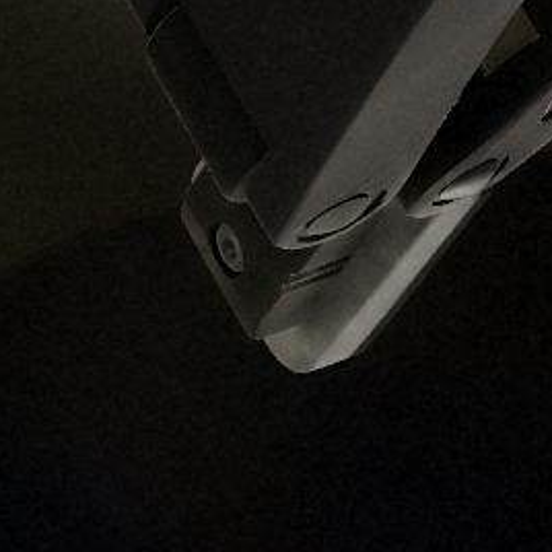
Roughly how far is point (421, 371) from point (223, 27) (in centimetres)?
33.2

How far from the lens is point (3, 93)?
0.657 metres

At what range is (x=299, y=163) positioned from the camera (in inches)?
10.68

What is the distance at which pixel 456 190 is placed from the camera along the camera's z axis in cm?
29.6

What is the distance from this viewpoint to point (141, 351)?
0.589m

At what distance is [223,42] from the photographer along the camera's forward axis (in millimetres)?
274

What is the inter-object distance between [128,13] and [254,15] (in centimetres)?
39.4

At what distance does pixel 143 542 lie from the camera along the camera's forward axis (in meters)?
0.587

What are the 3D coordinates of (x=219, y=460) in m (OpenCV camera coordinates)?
(-0.009, 0.030, 0.595)

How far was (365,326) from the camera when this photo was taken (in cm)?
32.6

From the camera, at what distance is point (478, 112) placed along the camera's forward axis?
0.949 ft

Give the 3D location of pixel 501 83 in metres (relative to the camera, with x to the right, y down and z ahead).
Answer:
(0.018, -0.015, 0.288)

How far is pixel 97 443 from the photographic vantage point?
58.2cm

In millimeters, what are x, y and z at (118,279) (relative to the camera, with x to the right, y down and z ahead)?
(-25, 0, 587)
